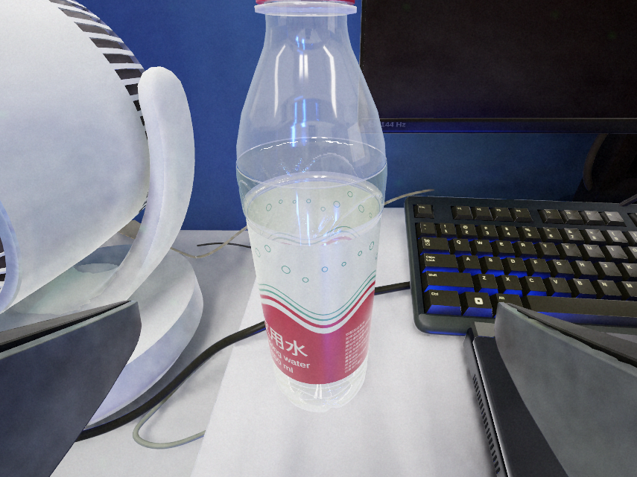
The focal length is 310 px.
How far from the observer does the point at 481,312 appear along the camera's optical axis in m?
0.234

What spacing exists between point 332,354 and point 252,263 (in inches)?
11.07

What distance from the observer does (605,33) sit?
197 millimetres

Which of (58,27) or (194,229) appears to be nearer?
(58,27)

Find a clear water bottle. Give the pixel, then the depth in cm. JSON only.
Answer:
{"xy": [292, 220], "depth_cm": 11.5}

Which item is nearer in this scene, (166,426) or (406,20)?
(406,20)

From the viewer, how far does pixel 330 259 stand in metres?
0.126

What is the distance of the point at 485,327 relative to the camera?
0.207m

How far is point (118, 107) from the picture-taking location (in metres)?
0.210

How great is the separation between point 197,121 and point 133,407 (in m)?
0.323

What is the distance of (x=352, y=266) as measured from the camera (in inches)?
5.23

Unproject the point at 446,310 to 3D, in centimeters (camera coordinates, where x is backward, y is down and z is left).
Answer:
(-23.8, 5.7, -10.2)

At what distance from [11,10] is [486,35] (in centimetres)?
27.5

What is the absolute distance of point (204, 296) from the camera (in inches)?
14.68

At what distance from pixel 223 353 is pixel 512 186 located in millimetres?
429

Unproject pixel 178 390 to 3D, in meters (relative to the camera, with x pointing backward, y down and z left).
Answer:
(-0.276, 0.131, 0.118)

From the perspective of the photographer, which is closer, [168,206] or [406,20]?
[406,20]

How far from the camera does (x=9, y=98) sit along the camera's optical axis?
152mm
